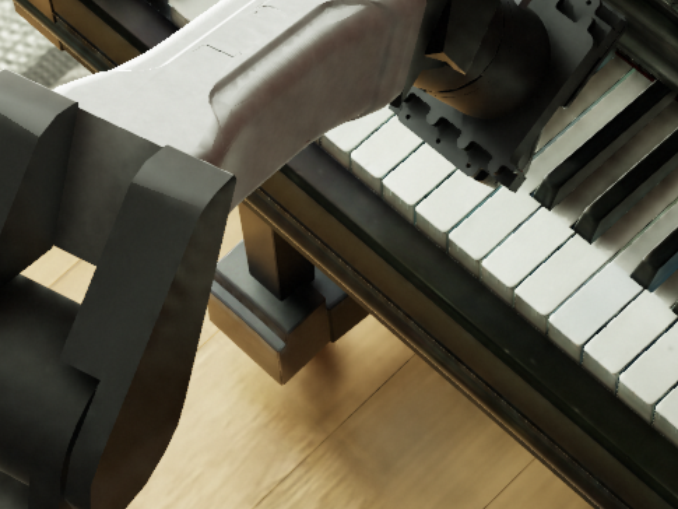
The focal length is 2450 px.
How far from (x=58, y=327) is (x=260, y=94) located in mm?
112

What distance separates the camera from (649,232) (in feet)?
4.150

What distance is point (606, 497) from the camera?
1269 mm

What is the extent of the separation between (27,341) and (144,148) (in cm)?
7.4

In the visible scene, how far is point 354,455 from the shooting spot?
6.662ft

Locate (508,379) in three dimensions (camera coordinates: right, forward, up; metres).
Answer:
(0.087, 1.264, -0.065)

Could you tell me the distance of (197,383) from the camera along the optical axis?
206.8cm

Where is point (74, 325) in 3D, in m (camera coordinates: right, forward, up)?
(-0.085, 0.784, -0.023)

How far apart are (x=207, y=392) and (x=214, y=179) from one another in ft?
4.239

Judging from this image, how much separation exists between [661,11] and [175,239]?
0.571 m

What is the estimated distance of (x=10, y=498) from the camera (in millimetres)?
833

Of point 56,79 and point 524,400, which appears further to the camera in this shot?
point 56,79

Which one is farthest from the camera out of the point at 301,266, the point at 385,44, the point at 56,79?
the point at 56,79

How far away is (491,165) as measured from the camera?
3.673 ft

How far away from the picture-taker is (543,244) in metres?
1.262

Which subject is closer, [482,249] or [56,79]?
[482,249]

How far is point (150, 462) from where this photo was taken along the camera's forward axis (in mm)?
832

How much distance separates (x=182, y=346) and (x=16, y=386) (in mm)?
57

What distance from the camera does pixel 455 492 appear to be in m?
2.010

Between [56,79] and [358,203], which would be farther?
[56,79]

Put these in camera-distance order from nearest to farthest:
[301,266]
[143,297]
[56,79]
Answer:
[143,297]
[301,266]
[56,79]

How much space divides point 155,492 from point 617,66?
823 mm

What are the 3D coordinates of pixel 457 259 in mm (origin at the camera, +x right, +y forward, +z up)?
(62, 1280, -3)
